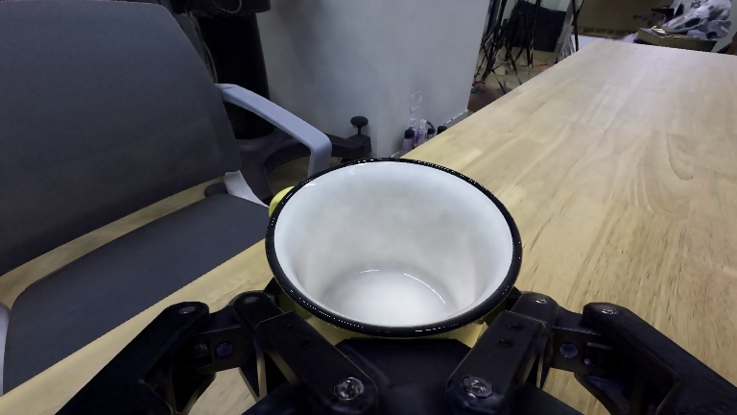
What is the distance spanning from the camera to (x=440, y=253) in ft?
0.557

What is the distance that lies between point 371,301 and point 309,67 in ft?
5.370

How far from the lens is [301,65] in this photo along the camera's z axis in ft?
5.314

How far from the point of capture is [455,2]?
1.533 meters

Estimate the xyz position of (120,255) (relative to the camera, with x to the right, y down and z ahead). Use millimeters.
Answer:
(-455, 87, 565)

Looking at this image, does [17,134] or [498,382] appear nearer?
[498,382]

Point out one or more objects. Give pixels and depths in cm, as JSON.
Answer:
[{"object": "yellow mug", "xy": [410, 245], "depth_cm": 18.2}]

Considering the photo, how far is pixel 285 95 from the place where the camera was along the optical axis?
1840mm

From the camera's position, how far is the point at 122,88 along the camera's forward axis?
0.522 meters

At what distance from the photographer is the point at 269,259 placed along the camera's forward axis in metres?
0.104

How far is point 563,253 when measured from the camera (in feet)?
0.842

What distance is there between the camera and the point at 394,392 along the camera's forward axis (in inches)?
2.68

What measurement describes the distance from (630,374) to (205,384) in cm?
13.1

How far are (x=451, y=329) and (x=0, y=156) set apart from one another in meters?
0.657

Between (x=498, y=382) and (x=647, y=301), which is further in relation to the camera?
(x=647, y=301)

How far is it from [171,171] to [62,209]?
0.575 feet

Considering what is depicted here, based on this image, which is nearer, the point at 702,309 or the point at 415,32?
the point at 702,309

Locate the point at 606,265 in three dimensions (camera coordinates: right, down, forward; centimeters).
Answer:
(19.0, 4.6, 24.6)
